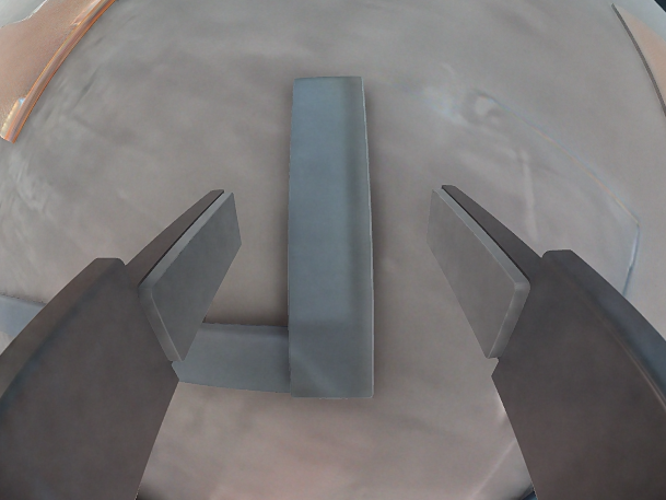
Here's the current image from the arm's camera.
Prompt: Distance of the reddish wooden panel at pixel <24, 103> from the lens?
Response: 12.7 centimetres

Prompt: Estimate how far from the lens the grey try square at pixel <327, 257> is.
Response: 10.9 centimetres

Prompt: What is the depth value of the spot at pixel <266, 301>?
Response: 12.0 centimetres

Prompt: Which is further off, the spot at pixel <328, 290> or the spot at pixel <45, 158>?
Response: The spot at pixel <45, 158>

